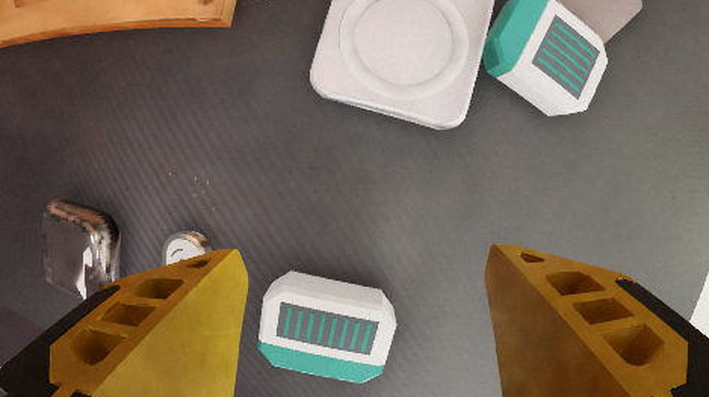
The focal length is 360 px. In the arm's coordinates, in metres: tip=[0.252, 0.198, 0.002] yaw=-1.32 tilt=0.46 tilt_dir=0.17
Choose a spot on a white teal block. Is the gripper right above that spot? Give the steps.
White teal block: pixel (534, 44)
Spot straight below the gripper: (361, 213)
Gap right in the picture ≈ 0.073 m
Gap up in the picture ≈ 0.073 m
Picture right, in the arm's axes = (cos(yaw), sin(yaw)) = (cos(-1.32), sin(-1.32)) = (0.248, -0.969)
Picture up, in the arm's axes = (-sin(yaw), cos(yaw)) = (0.969, 0.248)
Move = gap right × picture right + gap up × picture up = 0.073 × (0.248, -0.969) + 0.073 × (0.969, 0.248) = (0.089, -0.053) m
Target = tip + move = (0.252, 0.198) + (0.089, -0.053) = (0.341, 0.145) m
Length of the move = √(0.089² + (-0.053)²) = 0.104 m
Lined up (within 0.02 m)? 0.104 ≥ 0.02, so no
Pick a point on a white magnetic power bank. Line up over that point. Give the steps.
White magnetic power bank: pixel (374, 36)
Spot straight below the gripper: (361, 213)
Gap right in the picture ≈ 0.007 m
Gap up in the picture ≈ 0.076 m
Picture right, in the arm's axes = (cos(yaw), sin(yaw)) = (cos(-1.32), sin(-1.32)) = (0.248, -0.969)
Picture up, in the arm's axes = (-sin(yaw), cos(yaw)) = (0.969, 0.248)
Move = gap right × picture right + gap up × picture up = 0.007 × (0.248, -0.969) + 0.076 × (0.969, 0.248) = (0.075, 0.012) m
Target = tip + move = (0.252, 0.198) + (0.075, 0.012) = (0.327, 0.210) m
Length of the move = √(0.075² + 0.012²) = 0.076 m
Lined up to begin with (within 0.02 m)? 0.076 ≥ 0.02, so no
